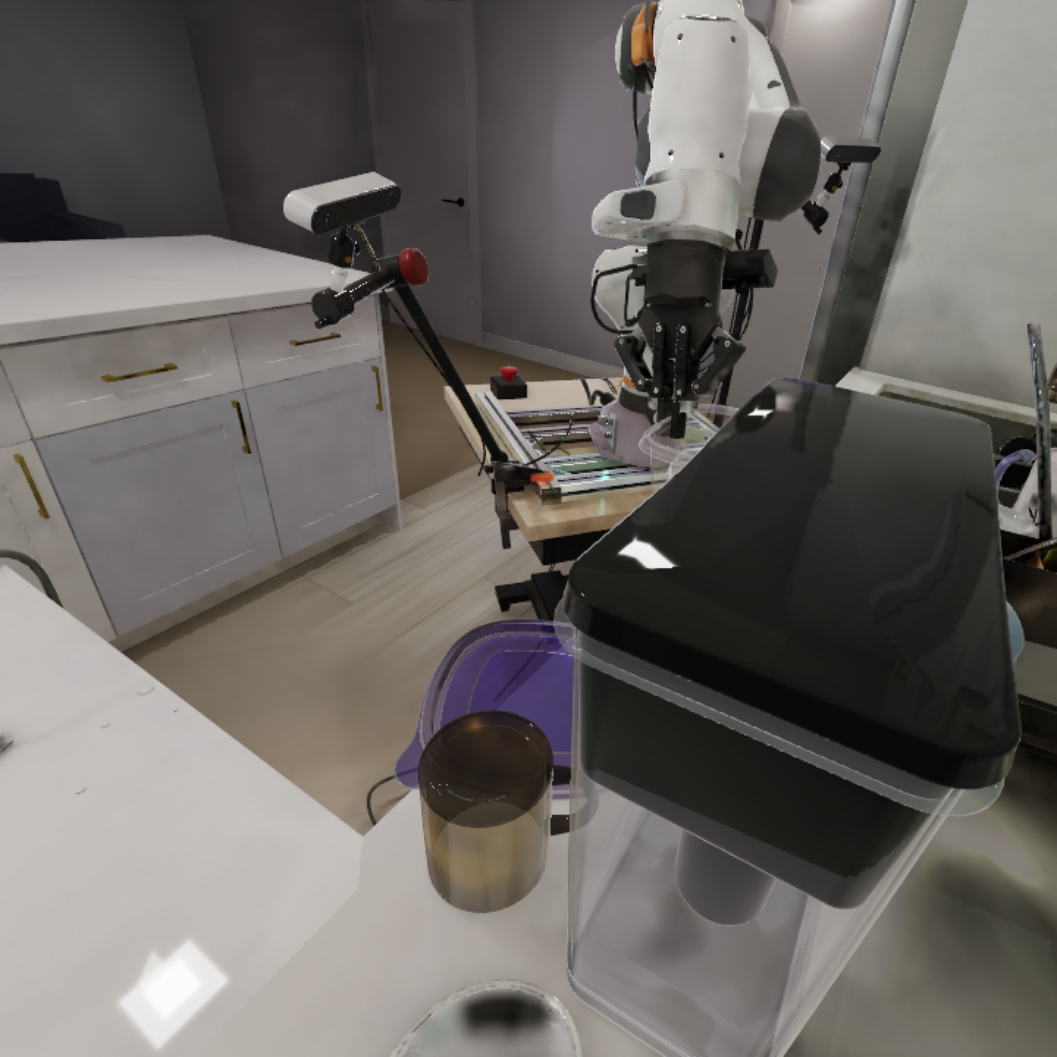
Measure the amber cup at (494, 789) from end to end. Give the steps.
Actual span ≈ 11.0 cm
Opposite edges: (494, 710), (494, 911)
Apparent span = 911 - 710 = 201 px
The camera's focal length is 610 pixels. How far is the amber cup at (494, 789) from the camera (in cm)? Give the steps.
Distance = focal length × actual span / apparent span = 610 × 11.0 / 201 = 33.4 cm
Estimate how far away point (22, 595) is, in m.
0.53
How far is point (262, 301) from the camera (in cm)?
156.4
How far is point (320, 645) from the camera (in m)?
1.80
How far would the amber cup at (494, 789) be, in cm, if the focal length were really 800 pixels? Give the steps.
Distance = focal length × actual span / apparent span = 800 × 11.0 / 201 = 43.8 cm
